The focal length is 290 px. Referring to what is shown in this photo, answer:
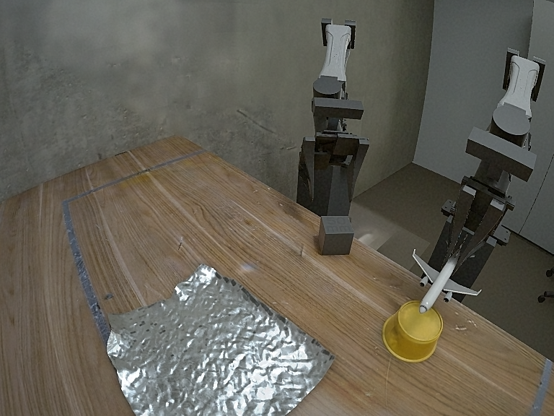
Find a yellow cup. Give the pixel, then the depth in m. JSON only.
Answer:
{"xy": [412, 328], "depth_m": 0.327}

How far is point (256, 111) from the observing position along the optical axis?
1252 mm

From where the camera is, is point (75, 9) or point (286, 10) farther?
point (286, 10)

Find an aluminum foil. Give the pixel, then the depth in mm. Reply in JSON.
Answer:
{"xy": [177, 358], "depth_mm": 330}

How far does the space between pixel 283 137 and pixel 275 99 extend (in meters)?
0.22

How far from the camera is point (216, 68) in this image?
102.5cm

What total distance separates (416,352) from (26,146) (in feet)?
3.67

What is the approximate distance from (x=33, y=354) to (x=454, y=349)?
0.65 m

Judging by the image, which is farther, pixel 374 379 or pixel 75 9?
pixel 75 9

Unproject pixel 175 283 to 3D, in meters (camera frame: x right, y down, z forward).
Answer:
(-0.169, 0.126, 0.444)

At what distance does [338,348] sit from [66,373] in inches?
15.51

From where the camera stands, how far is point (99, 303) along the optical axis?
1.284ft

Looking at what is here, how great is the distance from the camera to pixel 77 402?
248 mm

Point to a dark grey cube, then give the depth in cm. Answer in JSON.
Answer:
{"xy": [337, 237], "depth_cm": 48.6}

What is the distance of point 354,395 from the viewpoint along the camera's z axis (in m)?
0.29

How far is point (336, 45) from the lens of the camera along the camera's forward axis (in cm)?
61.3

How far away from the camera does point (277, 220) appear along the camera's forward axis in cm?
59.6

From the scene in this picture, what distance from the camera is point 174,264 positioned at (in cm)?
48.0

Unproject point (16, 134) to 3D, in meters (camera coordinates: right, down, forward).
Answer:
(-0.822, -0.231, 0.613)

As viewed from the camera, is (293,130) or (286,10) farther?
(293,130)
